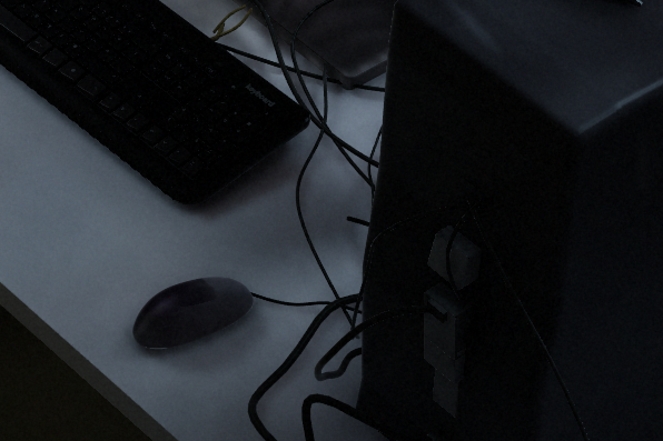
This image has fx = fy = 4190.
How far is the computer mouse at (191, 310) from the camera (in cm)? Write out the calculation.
Real size ≈ 11.5 cm
Endpoints: (132, 330), (250, 291)
Apparent size = √((250 - 132)² + (330 - 291)²) = 124 px
Depth = focal length · real size / apparent size = 4190 · 11.5 / 124 = 388.6 cm
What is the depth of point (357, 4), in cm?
410.8
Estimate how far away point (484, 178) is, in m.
3.41
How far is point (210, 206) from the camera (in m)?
3.92
